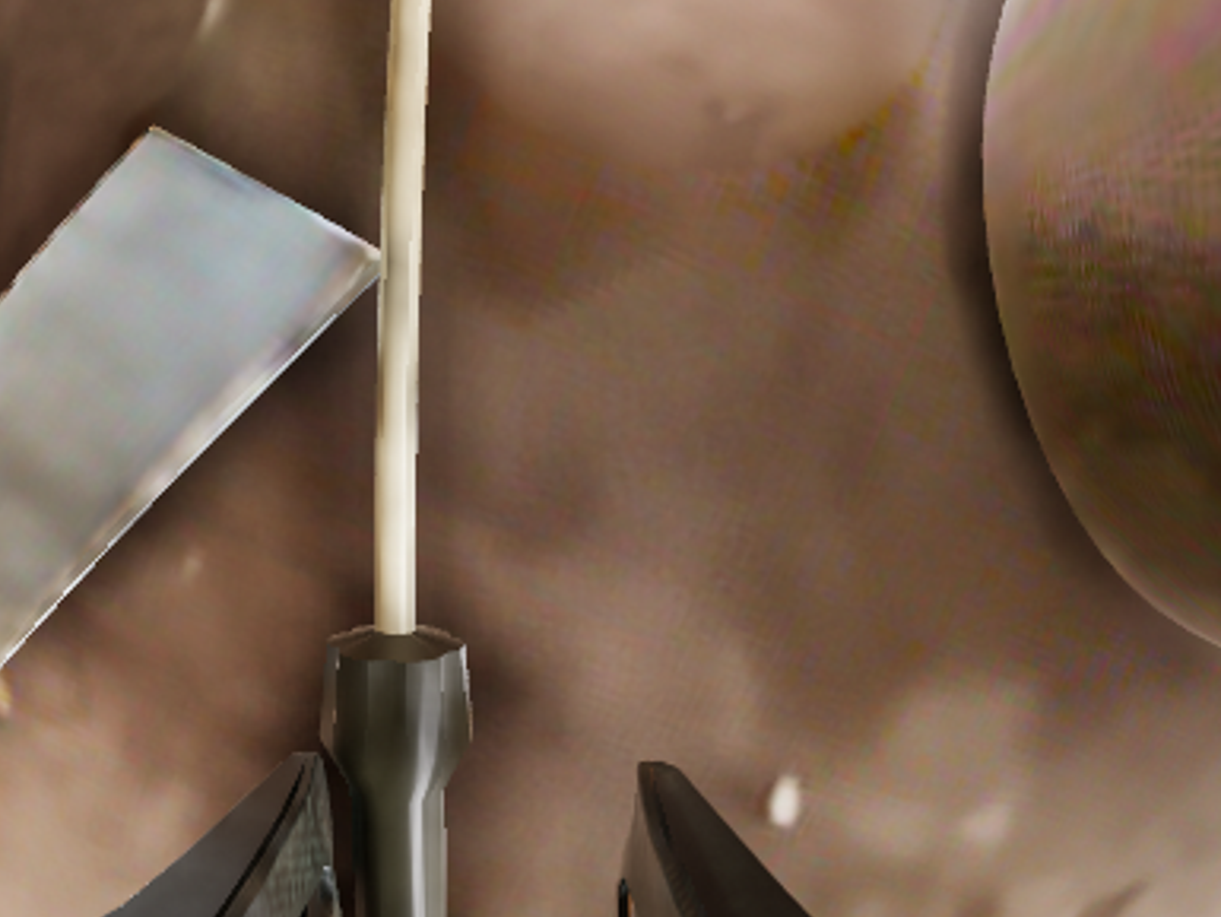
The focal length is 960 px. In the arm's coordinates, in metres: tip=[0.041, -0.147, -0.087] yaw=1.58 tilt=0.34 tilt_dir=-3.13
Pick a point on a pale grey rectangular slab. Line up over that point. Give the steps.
Pale grey rectangular slab: at (150, 347)
Going straight down, the gripper lands at: (474, 772)
Error right in the picture ≈ -0.035 m
Error up in the picture ≈ 0.047 m
Picture right, in the arm's axes = (cos(yaw), sin(yaw)) = (cos(1.58), sin(1.58)) = (-0.009, 1.000)
Picture up, in the arm's axes = (-sin(yaw), cos(yaw)) = (-1.000, -0.009)
Move = error right × picture right + error up × picture up = -0.035 × (-0.009, 1.000) + 0.047 × (-1.000, -0.009) = (-0.047, -0.035) m
New position = tip + move = (0.041, -0.147) + (-0.047, -0.035) = (-0.006, -0.182) m
Length of the move = √((-0.047)² + (-0.035)²) = 0.059 m
Lined up before moving (within 0.02 m)? 0.059 ≥ 0.02, so no
